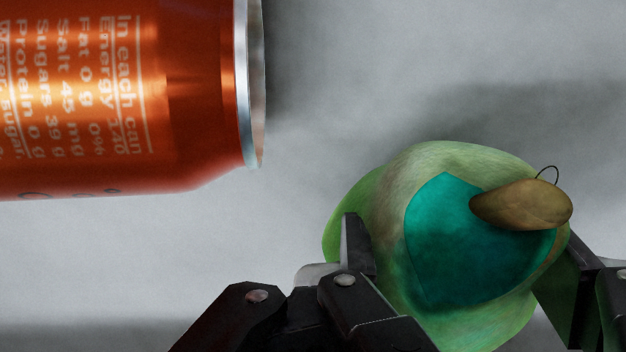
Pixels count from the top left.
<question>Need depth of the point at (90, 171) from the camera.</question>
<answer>0.135 m</answer>
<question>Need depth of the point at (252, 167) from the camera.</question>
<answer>0.149 m</answer>
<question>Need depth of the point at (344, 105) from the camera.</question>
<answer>0.199 m</answer>
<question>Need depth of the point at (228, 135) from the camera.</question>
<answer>0.136 m</answer>
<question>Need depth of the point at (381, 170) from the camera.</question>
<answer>0.163 m</answer>
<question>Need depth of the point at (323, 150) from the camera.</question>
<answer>0.209 m</answer>
